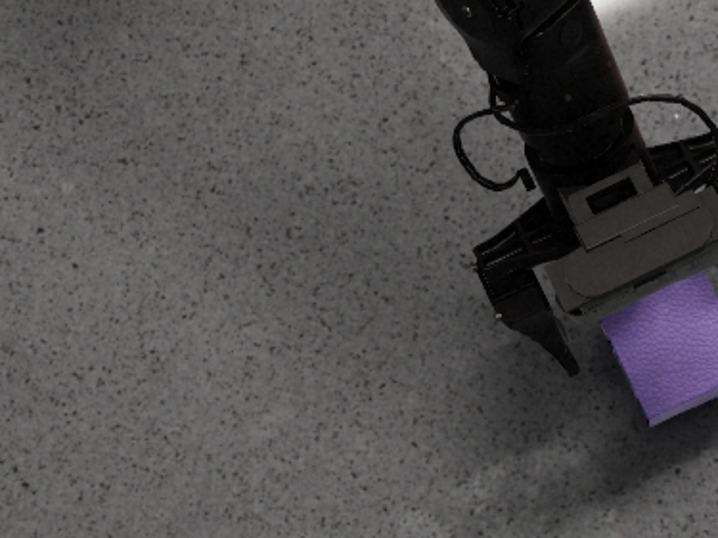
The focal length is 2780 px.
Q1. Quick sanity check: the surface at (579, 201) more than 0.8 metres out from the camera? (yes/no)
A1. yes

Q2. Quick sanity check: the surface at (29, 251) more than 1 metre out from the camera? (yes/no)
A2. yes

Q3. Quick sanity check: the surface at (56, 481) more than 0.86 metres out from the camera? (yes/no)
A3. yes

